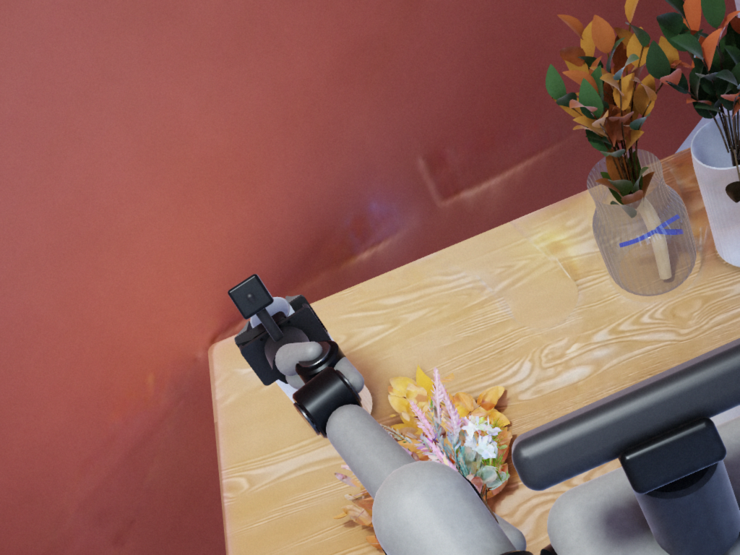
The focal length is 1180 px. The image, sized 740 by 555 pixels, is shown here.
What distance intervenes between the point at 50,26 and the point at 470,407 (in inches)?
29.78

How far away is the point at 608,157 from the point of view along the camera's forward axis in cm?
154.0

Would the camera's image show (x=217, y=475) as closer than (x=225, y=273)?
No

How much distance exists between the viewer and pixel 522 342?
1672 mm

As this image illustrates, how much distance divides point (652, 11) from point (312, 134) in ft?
3.20

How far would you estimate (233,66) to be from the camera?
1789mm

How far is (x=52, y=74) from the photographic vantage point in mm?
1578

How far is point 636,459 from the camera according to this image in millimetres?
700

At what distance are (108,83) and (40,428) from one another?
522mm

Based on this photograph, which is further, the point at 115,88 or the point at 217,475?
the point at 217,475

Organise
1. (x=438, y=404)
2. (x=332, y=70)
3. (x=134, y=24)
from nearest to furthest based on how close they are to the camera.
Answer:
1. (x=438, y=404)
2. (x=134, y=24)
3. (x=332, y=70)

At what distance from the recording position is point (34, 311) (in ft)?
5.50

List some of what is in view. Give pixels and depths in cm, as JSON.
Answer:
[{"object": "flower bouquet", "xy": [472, 444], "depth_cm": 148.9}, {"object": "leafy branches", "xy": [712, 74], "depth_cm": 134.2}]

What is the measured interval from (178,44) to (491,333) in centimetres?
61.7

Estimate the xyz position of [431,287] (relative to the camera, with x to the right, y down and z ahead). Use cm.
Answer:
(9.5, 1.5, 180.4)

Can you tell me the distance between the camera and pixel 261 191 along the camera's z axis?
1.91 m

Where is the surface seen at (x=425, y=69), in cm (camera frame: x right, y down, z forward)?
(9.8, -36.9, 209.1)

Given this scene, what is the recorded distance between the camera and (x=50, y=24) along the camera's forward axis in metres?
1.55
